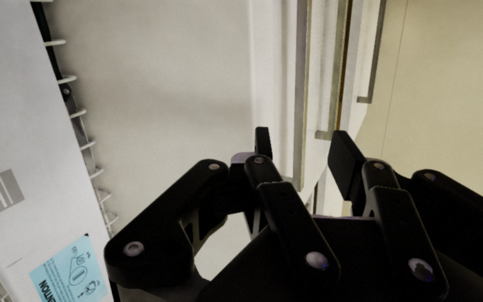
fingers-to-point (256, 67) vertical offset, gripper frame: up by 2.8 cm
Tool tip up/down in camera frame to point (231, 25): up
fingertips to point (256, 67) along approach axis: 6.4 cm
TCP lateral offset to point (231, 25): left by 4.1 cm
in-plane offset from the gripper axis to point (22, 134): left by 21.7 cm, down by 3.0 cm
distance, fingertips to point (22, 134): 23.0 cm
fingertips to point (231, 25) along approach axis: 6.7 cm
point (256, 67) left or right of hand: left
